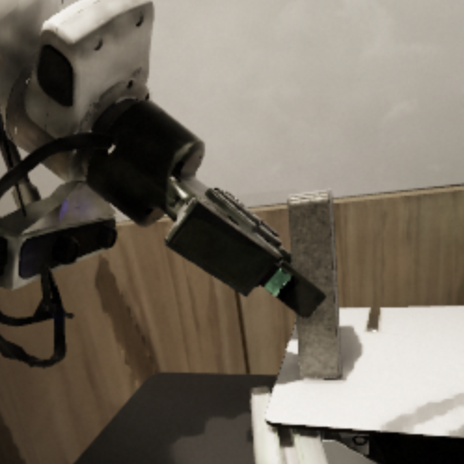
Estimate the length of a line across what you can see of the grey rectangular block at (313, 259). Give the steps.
Physical span ≈ 12.5 cm
Endpoints: (309, 192), (321, 377)
Apparent span = √((321 − 309)² + (377 − 192)²) = 185 px
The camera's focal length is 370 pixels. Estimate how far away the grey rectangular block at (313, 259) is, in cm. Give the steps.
Distance from the camera = focal length × physical span / apparent span = 370 × 12.5 / 185 = 25.0 cm
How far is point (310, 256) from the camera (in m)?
0.236
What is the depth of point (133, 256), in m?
0.738
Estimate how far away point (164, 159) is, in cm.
22.6
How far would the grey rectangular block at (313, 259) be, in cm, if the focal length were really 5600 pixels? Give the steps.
Distance from the camera = focal length × physical span / apparent span = 5600 × 12.5 / 185 = 378.4 cm
